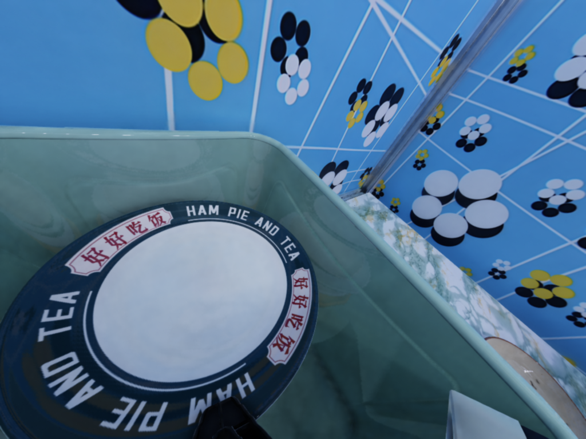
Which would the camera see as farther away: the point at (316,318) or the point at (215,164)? point at (215,164)
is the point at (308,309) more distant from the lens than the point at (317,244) No
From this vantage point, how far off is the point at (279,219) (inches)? 9.7
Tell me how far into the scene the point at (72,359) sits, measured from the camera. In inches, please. 3.5
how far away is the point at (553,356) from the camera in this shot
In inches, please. 15.2
